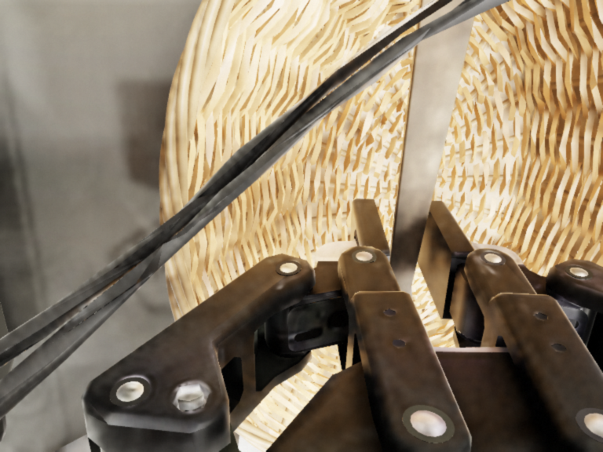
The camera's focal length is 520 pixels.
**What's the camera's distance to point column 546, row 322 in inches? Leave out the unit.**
3.8

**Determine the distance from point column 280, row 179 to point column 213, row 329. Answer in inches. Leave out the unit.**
3.8

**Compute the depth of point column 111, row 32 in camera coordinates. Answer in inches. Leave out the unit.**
6.9

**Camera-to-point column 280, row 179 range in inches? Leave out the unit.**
7.4

